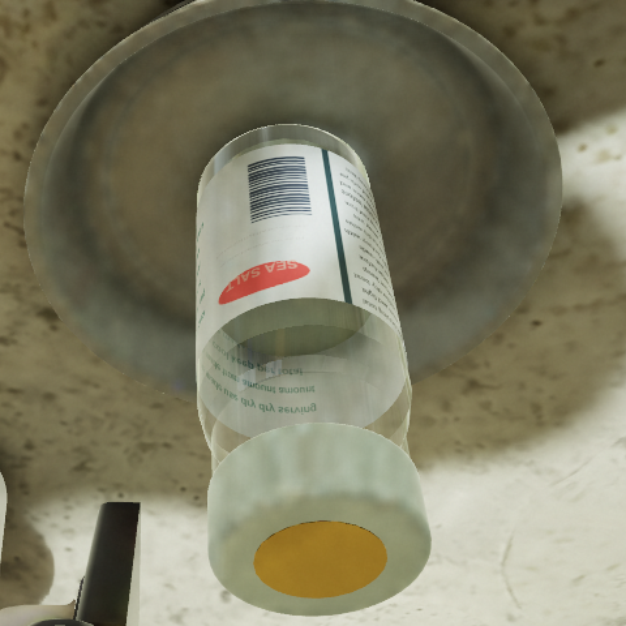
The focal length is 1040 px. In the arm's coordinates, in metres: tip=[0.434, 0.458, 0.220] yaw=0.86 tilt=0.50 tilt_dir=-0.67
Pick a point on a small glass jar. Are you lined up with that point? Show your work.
Small glass jar: at (266, 266)
Spot straight below the gripper: (316, 113)
Offset right in the picture: about -0.016 m
Offset up in the picture: about -0.002 m
Picture right, in the arm's axes = (cos(yaw), sin(yaw)) = (cos(0.86), sin(0.86)) = (0.652, 0.758)
Picture up, in the arm's axes = (-sin(yaw), cos(yaw)) = (-0.758, 0.652)
Move = offset right * picture right + offset up * picture up = -0.016 * (0.652, 0.758) + (-0.002) * (-0.758, 0.652) = (-0.009, -0.013) m
Goal = tip + move = (0.434, 0.458) + (-0.009, -0.013) = (0.425, 0.445) m
Distance to move = sqrt((-0.009)^2 + (-0.013)^2) = 0.016 m
Lined up (within 0.02 m)? 0.016 < 0.02, so yes
